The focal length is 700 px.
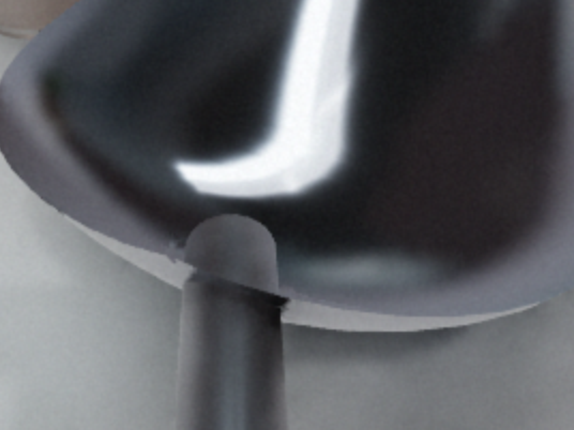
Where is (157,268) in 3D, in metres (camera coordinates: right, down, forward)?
(-0.022, 0.009, 0.119)

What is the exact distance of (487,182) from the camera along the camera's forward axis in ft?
0.528

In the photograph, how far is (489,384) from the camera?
15.3 cm

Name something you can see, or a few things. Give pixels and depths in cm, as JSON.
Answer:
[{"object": "metal scoop", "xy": [273, 176], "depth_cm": 17.9}]

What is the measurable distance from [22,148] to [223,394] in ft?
0.261

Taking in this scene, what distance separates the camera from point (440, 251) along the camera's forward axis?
0.514 feet

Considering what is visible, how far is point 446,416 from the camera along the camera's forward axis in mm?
151

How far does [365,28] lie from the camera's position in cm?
19.7

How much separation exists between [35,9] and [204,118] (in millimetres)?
68

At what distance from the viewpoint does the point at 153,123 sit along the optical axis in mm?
178

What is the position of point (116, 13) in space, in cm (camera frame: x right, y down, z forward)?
(-4.4, -5.2, 17.4)

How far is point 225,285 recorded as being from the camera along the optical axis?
4.39 inches

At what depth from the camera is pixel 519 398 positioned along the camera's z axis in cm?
15.1

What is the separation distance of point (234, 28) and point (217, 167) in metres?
0.042

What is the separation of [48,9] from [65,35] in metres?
0.046

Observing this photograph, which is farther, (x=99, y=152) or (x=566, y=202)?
(x=99, y=152)
